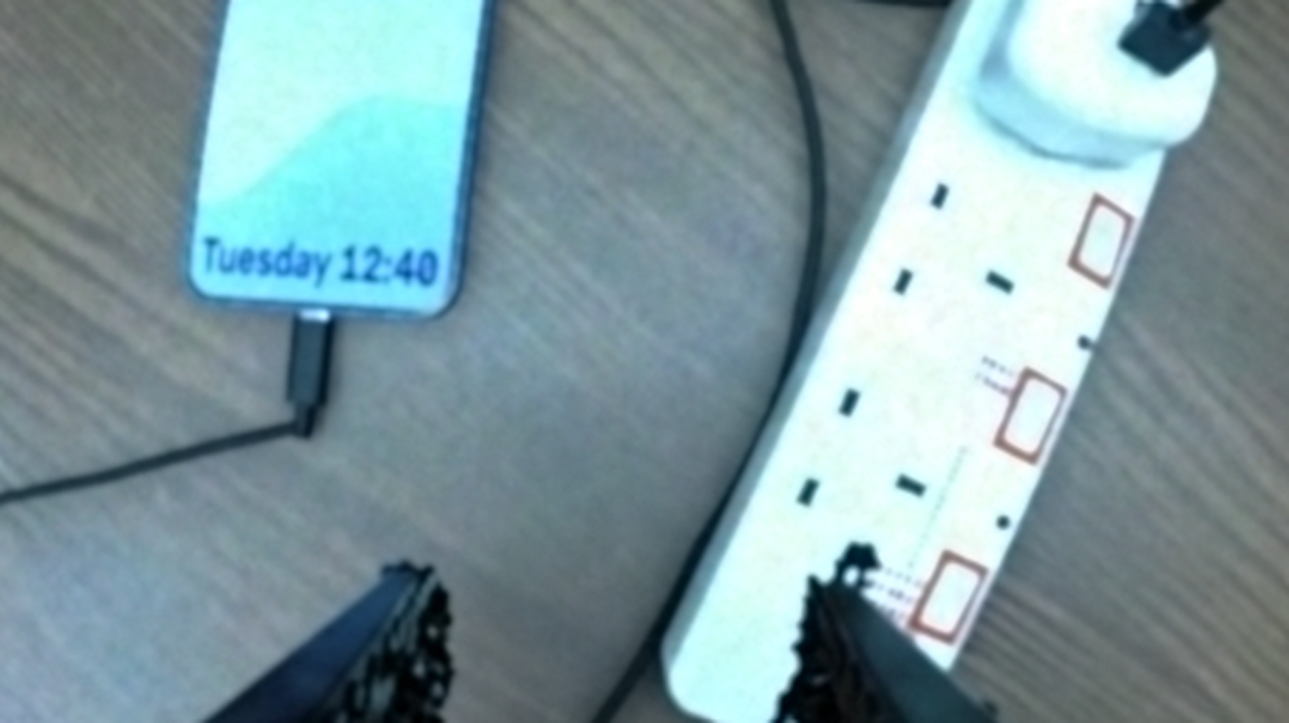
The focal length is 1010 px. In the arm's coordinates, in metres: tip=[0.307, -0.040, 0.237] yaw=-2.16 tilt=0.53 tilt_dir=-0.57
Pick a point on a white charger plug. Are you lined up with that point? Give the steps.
White charger plug: at (1041, 24)
Spot straight below the gripper: (643, 482)
Gap right in the picture ≈ 0.080 m
Gap up in the picture ≈ 0.100 m
Picture right, in the arm's axes = (cos(yaw), sin(yaw)) = (cos(-2.16), sin(-2.16)) = (-0.556, -0.831)
Picture up, in the arm's axes = (-sin(yaw), cos(yaw)) = (0.831, -0.556)
Move = gap right × picture right + gap up × picture up = 0.080 × (-0.556, -0.831) + 0.100 × (0.831, -0.556) = (0.039, -0.122) m
New position = tip + move = (0.307, -0.040) + (0.039, -0.122) = (0.346, -0.162) m
Length of the move = √(0.039² + (-0.122)²) = 0.128 m
Lined up (within 0.02 m)? 0.128 ≥ 0.02, so no
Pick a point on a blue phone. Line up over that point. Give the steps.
Blue phone: at (349, 177)
Spot straight below the gripper: (643, 482)
Gap right in the picture ≈ -0.076 m
Gap up in the picture ≈ 0.076 m
Picture right, in the arm's axes = (cos(yaw), sin(yaw)) = (cos(-2.16), sin(-2.16)) = (-0.556, -0.831)
Picture up, in the arm's axes = (-sin(yaw), cos(yaw)) = (0.831, -0.556)
Move = gap right × picture right + gap up × picture up = -0.076 × (-0.556, -0.831) + 0.076 × (0.831, -0.556) = (0.105, 0.021) m
New position = tip + move = (0.307, -0.040) + (0.105, 0.021) = (0.412, -0.019) m
Length of the move = √(0.105² + 0.021²) = 0.107 m
Lined up before the move (within 0.02 m)? 0.107 ≥ 0.02, so no
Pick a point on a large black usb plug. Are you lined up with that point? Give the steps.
Large black usb plug: at (1171, 38)
Spot straight below the gripper: (643, 482)
Gap right in the picture ≈ 0.103 m
Gap up in the picture ≈ 0.095 m
Picture right, in the arm's axes = (cos(yaw), sin(yaw)) = (cos(-2.16), sin(-2.16)) = (-0.556, -0.831)
Picture up, in the arm's axes = (-sin(yaw), cos(yaw)) = (0.831, -0.556)
Move = gap right × picture right + gap up × picture up = 0.103 × (-0.556, -0.831) + 0.095 × (0.831, -0.556) = (0.022, -0.138) m
New position = tip + move = (0.307, -0.040) + (0.022, -0.138) = (0.329, -0.178) m
Length of the move = √(0.022² + (-0.138)²) = 0.140 m
Lined up (within 0.02 m)? 0.140 ≥ 0.02, so no
